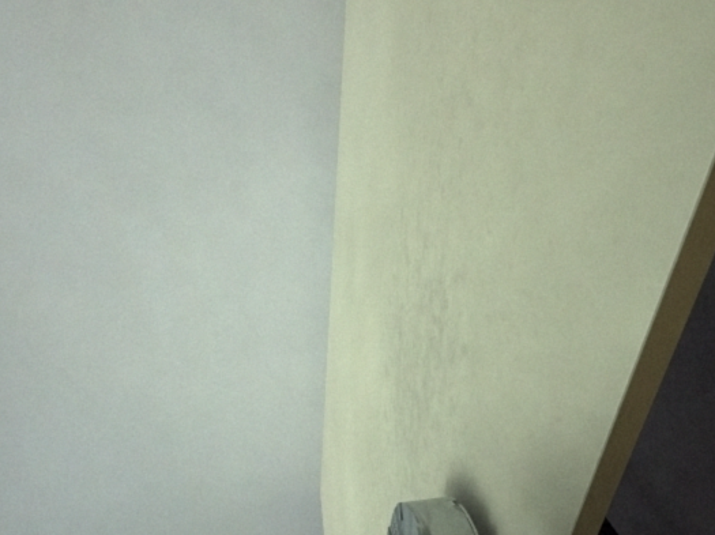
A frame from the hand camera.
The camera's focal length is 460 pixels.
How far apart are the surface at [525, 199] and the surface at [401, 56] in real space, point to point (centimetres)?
27.4 cm

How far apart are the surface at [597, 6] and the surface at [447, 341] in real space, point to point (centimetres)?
18.7 cm

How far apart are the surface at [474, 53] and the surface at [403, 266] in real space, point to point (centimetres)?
18.0 cm

